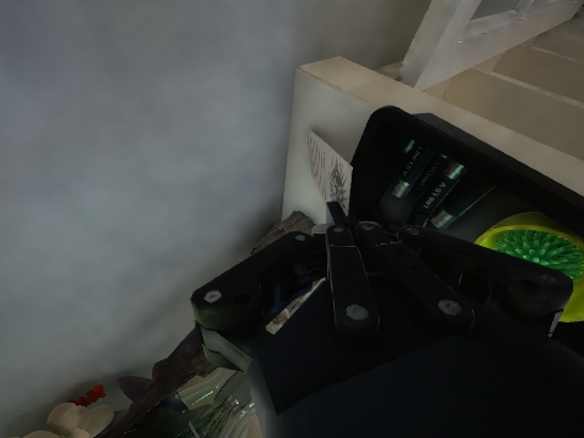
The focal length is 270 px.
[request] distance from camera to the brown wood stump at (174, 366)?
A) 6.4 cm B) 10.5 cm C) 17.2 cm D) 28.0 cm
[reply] D
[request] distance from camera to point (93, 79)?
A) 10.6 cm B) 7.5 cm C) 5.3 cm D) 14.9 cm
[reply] D
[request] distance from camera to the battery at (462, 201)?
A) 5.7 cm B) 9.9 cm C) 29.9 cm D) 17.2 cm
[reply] D
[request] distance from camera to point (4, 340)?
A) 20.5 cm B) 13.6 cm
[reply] A
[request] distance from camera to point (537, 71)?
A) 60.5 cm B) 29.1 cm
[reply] A
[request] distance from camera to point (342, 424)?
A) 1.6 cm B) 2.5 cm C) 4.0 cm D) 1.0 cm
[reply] C
